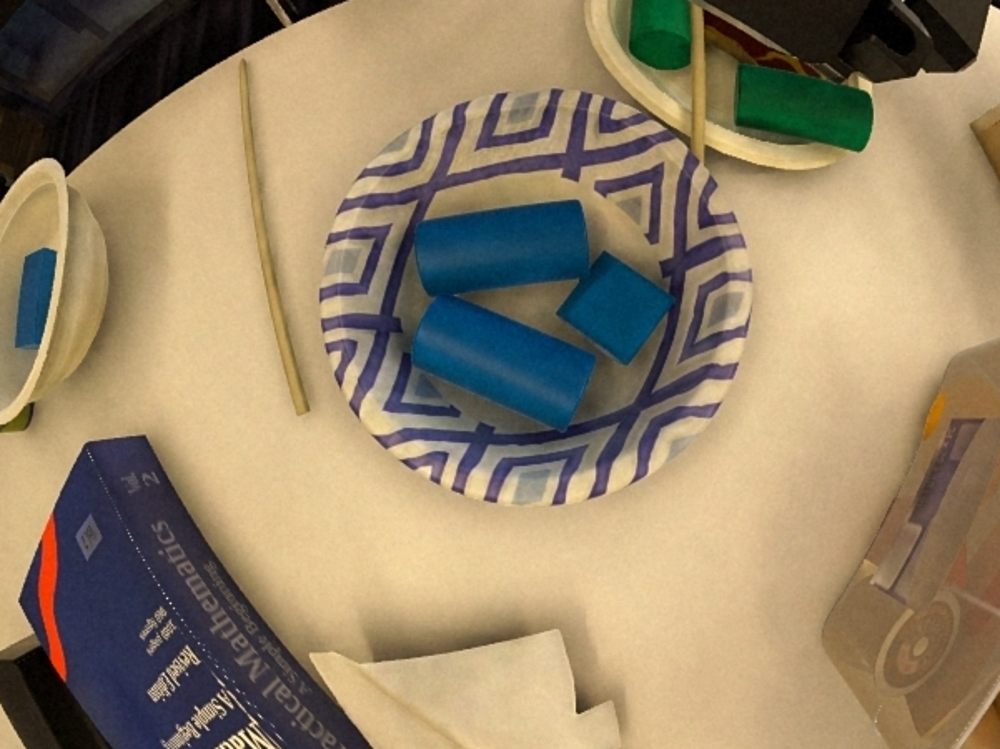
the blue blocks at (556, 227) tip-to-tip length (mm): 59
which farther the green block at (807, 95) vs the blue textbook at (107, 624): blue textbook
